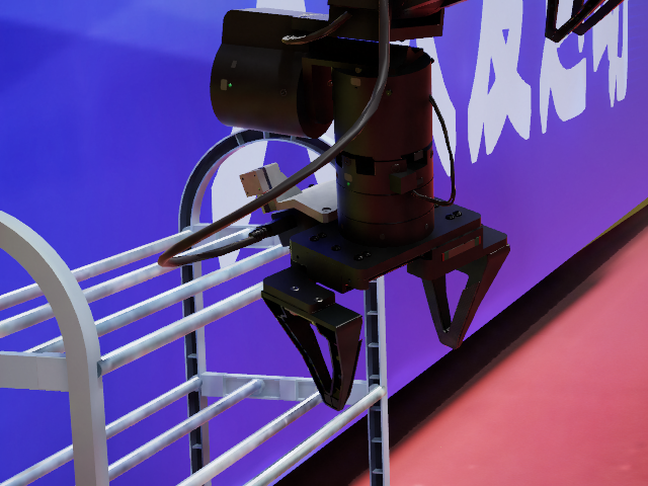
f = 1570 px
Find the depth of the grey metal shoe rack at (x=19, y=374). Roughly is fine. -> ~3 ft
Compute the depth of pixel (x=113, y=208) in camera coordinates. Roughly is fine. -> ~6 ft
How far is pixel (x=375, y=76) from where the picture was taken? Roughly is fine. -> ~3 ft
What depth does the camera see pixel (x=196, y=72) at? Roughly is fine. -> ~6 ft
